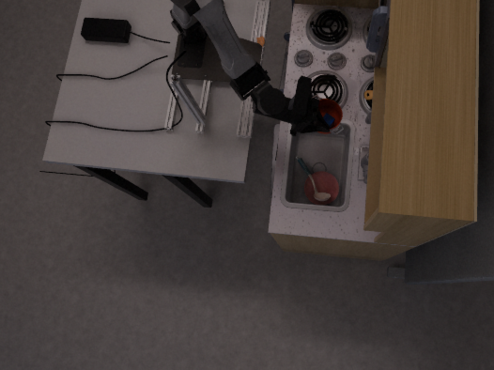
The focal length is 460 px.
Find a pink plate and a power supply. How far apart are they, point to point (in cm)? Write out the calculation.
Pink plate: pixel (327, 185), depth ~ 130.9 cm
Power supply: pixel (106, 29), depth ~ 129.4 cm
Difference in the image plane ~ 75.9 cm
Depth difference = 130.9 - 129.4 = 1.5 cm
Distance = sqrt(difference in the image plane**2 + depth difference**2) = sqrt(75.9**2 + 1.5**2) = 75.9 cm
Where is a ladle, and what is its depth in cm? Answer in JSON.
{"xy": [318, 196], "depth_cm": 129.8}
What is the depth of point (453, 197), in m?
0.768
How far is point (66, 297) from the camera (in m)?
1.817
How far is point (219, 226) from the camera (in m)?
1.848
